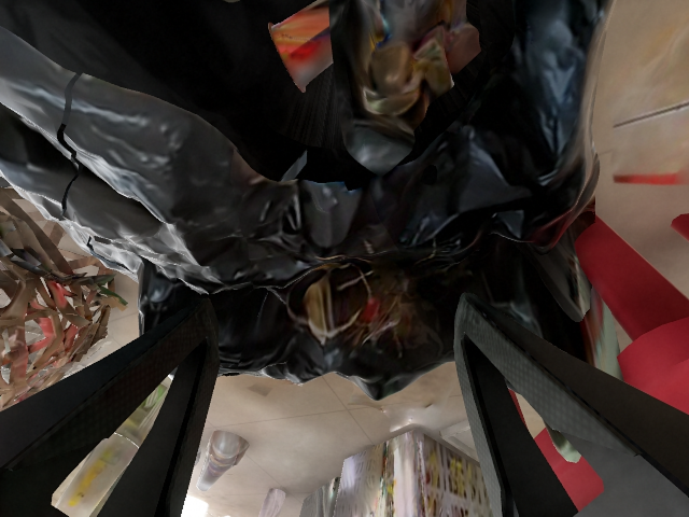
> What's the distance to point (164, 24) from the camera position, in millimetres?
309 mm.
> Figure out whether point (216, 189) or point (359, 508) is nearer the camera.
Point (216, 189).
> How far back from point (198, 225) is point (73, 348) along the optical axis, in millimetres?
274 mm.
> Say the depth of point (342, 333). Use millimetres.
313 mm.
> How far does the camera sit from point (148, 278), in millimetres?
271 mm.
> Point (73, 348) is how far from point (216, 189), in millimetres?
467 mm.
